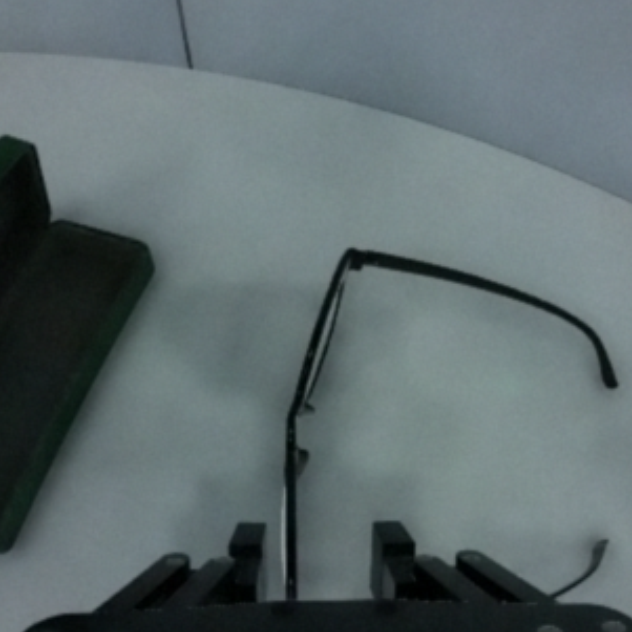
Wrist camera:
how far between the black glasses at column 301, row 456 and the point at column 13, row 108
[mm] approximately 336 mm
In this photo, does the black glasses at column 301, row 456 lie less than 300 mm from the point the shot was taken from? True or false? true
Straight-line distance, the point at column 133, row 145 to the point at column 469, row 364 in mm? approximately 233 mm
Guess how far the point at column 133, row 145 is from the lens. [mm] approximately 309 mm
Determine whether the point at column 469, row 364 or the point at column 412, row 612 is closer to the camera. the point at column 412, row 612
